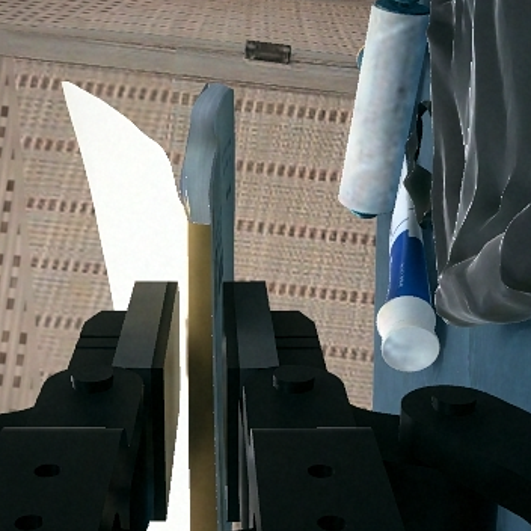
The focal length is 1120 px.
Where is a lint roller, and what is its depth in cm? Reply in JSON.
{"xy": [383, 133], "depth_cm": 84.3}
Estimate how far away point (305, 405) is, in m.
0.128
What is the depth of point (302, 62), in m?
1.111
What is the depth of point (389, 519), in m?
0.095
